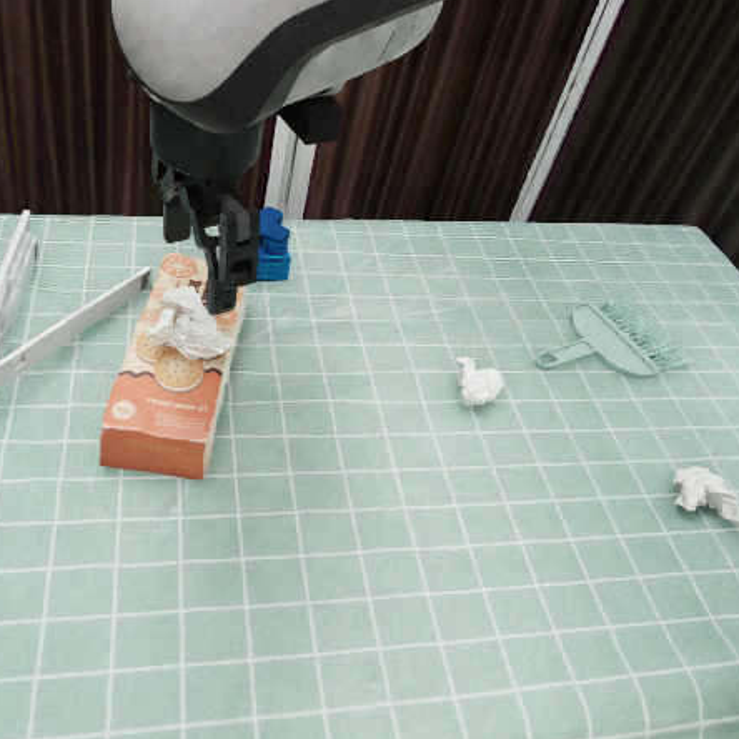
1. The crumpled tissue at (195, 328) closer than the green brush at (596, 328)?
yes
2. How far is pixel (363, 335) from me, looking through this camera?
779 millimetres
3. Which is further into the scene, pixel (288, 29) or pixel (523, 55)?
pixel (523, 55)
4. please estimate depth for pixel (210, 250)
505 millimetres
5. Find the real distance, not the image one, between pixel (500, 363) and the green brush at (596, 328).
144 millimetres
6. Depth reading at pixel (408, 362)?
765 millimetres
